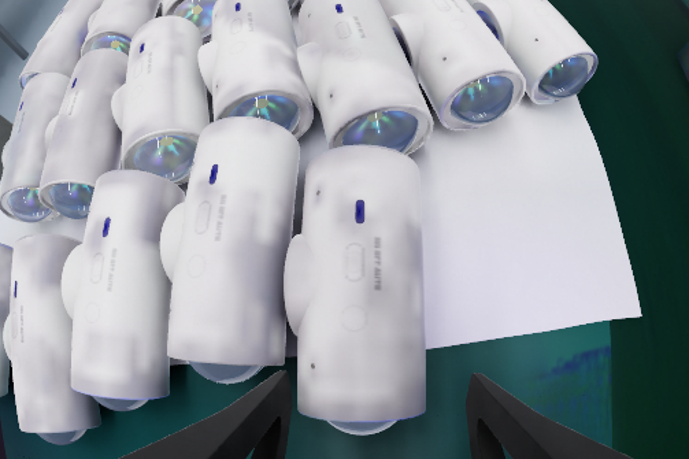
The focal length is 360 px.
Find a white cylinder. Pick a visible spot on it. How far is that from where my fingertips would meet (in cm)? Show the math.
Where the fingertips would meet: at (379, 389), depth ~ 11.1 cm
White cylinder: at (352, 373), depth ~ 10.9 cm
Forward = object depth - fingertip depth = 10.9 - 11.1 = -0.2 cm
Right of the fingertips ~ -0.8 cm
Down from the fingertips ~ -0.6 cm
Distance = sqrt(forward**2 + right**2 + down**2) = sqrt((-0.2)**2 + (-0.8)**2 + (-0.6)**2) = 1.0 cm
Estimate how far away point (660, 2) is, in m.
0.233
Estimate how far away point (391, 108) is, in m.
0.137
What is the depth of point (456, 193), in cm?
17.5
